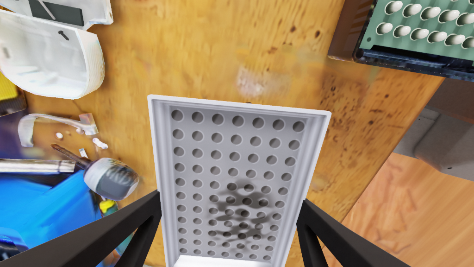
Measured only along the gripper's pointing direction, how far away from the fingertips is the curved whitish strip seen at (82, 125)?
8.7 centimeters.
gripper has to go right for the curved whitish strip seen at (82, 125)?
No.
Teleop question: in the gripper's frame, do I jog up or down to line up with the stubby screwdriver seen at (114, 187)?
Down.
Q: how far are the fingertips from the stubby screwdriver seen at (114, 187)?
14.0 centimeters.
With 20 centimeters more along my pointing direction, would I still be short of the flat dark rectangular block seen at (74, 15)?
No.
